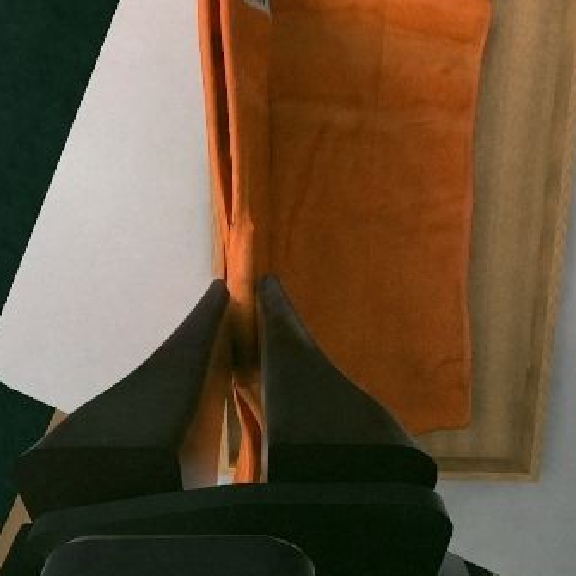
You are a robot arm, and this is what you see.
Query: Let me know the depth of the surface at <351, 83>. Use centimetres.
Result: 27.2 cm
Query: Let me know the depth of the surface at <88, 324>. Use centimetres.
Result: 35.2 cm
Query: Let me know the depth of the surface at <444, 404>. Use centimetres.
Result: 34.7 cm
